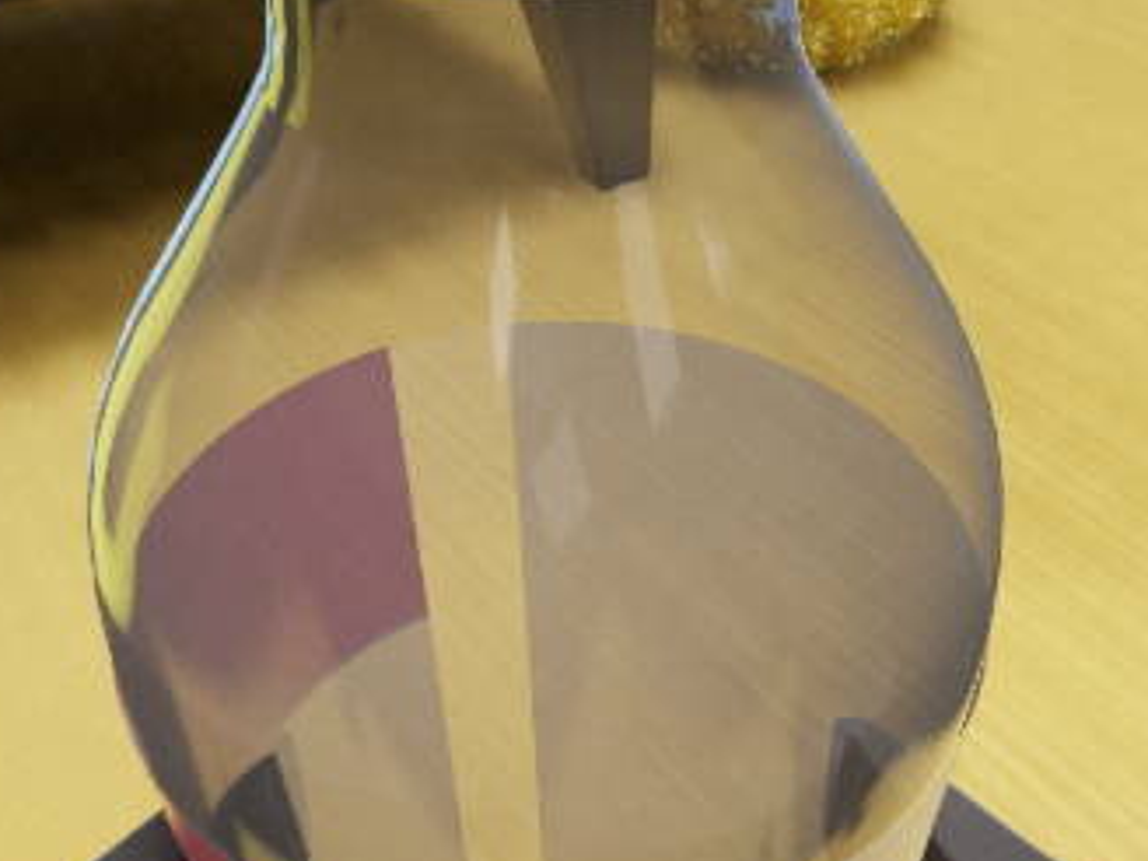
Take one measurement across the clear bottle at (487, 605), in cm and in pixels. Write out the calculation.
Physical size ≈ 4.4 cm
Opposite edges: (98, 605), (994, 605)
Apparent size = 994 − 98 = 896 px
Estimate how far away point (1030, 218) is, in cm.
38.3
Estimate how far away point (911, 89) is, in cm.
44.9
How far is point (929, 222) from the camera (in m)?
0.382
